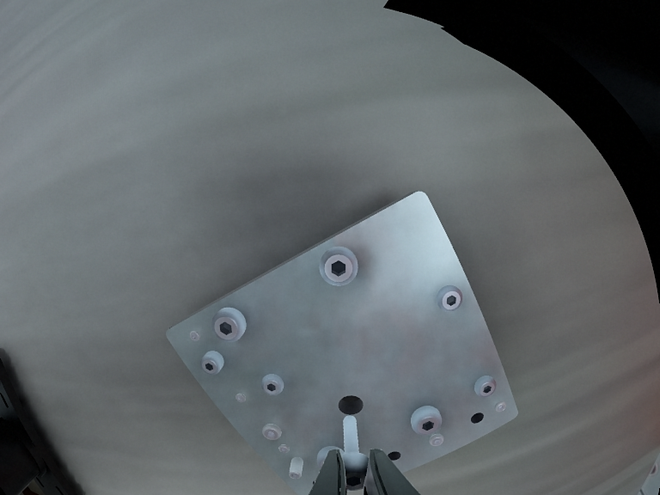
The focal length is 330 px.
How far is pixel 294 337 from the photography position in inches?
4.52

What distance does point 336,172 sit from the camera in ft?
0.469

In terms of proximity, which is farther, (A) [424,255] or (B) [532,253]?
(B) [532,253]

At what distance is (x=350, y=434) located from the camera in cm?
9.9

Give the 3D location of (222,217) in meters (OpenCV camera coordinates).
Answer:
(-0.051, -0.014, 0.148)

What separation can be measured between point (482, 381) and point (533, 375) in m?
0.078

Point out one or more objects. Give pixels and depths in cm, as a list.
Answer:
- silver metal hardware (395, 339): 11.3 cm

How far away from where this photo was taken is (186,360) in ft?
0.390

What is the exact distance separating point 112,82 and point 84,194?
66 mm

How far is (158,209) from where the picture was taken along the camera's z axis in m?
0.149

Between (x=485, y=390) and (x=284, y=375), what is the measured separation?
81 mm

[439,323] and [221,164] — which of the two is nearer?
[439,323]

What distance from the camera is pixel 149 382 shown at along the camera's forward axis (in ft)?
0.547

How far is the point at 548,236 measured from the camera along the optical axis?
0.469ft

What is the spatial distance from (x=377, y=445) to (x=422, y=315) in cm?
6.3

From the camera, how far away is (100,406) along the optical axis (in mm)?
174

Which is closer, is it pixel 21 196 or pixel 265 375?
pixel 265 375

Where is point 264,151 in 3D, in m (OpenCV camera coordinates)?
(-0.030, -0.044, 0.143)
